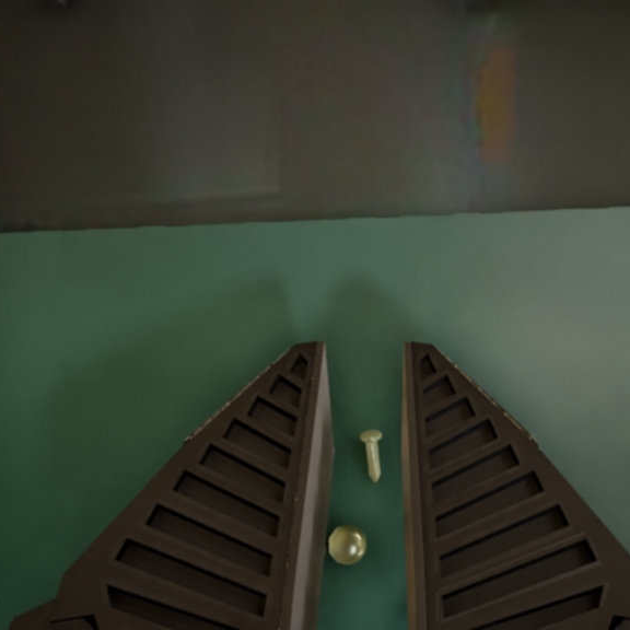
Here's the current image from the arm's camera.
lateral correction for the spot at pixel (195,308): Left
the screw @ (373,434) fingertip range: 0.8 inches
nearer to end effector the spot at pixel (360,342) vs the spot at pixel (208,257): The spot at pixel (360,342)
end effector to the spot at pixel (195,308) axial: 1.1 inches
